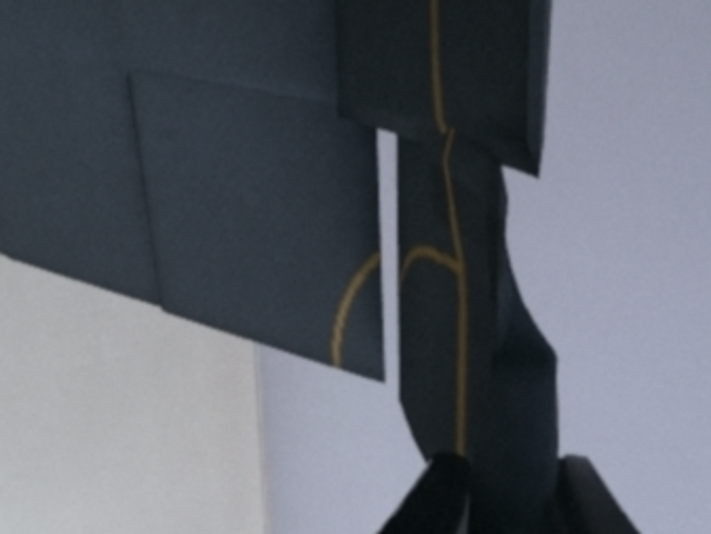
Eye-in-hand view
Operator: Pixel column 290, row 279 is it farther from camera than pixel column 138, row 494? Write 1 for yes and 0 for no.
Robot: 0
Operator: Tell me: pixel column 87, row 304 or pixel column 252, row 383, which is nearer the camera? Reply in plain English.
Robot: It's pixel column 87, row 304.
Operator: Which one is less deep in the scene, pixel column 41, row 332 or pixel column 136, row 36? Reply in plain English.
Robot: Pixel column 136, row 36, it seems.
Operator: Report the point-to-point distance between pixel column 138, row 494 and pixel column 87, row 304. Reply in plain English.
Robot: My estimate is 15.0cm.
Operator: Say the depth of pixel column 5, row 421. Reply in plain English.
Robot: Approximately 49.5cm.
